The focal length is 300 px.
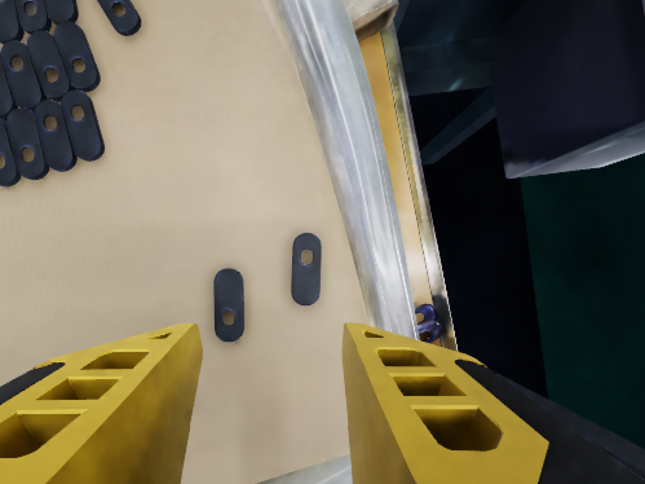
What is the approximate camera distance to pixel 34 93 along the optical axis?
0.637ft

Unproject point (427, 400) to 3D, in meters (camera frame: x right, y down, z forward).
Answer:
(0.017, 0.027, 0.052)

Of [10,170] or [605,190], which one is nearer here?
[10,170]

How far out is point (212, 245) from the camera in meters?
0.203

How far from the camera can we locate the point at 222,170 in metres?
0.209

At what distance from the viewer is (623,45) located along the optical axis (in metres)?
0.229

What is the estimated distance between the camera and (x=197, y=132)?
209 millimetres

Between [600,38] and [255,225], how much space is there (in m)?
0.275

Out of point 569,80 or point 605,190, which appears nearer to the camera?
point 569,80

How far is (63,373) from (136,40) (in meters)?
0.243

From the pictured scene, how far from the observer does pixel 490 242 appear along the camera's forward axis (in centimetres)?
105.6

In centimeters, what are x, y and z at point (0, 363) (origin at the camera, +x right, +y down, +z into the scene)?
(-21.9, 8.2, 18.0)

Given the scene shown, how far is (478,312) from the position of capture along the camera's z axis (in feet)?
3.380

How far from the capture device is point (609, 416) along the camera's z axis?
3.425 feet

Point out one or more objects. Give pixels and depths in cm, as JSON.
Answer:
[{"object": "brown cardboard sheet", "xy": [212, 70], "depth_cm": 21.5}]

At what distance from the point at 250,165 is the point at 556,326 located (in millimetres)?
1205

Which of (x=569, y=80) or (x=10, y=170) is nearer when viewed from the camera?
(x=10, y=170)

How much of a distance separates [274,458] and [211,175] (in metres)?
0.198
